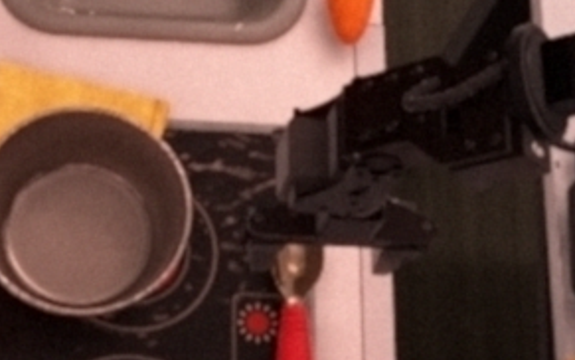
does the camera sit more than 39 centimetres from the metal pot at pixel (x=58, y=222)
yes
Estimate depth: the orange toy food at pixel (x=344, y=14). Answer in a sentence.
The camera is 85.4 centimetres from the orange toy food at pixel (x=344, y=14).
Pixel (x=166, y=95) — depth? Answer in a sentence.
That's 84.5 centimetres.
Who's closer to the camera, pixel (x=340, y=129) or pixel (x=234, y=347)? Tell me briefly.
Pixel (x=340, y=129), by the look of it.
I want to know how far the metal pot at pixel (x=58, y=222) is from the orange toy food at pixel (x=344, y=14). Tell me briefly.
approx 21.3 centimetres
